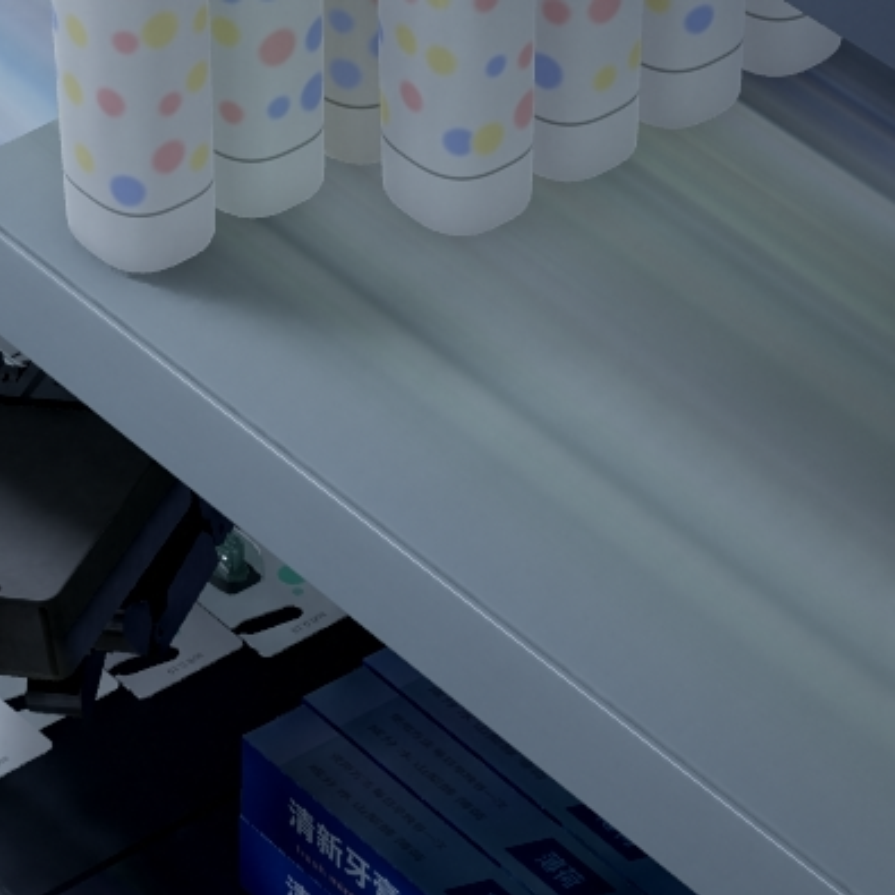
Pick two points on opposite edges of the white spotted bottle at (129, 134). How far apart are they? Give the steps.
Real size ≈ 5.0 cm
Opposite edges: (61, 137), (212, 132)
Size in the image = √((212 − 61)² + (137 − 132)²) = 151 px
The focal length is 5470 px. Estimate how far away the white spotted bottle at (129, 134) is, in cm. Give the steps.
Distance = focal length × real size / size in the image = 5470 × 5.0 / 151 = 181.1 cm
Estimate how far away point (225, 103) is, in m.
1.780
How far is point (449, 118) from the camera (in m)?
1.763
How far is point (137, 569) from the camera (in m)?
1.914
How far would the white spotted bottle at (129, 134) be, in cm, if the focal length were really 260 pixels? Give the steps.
Distance = focal length × real size / size in the image = 260 × 5.0 / 151 = 8.6 cm
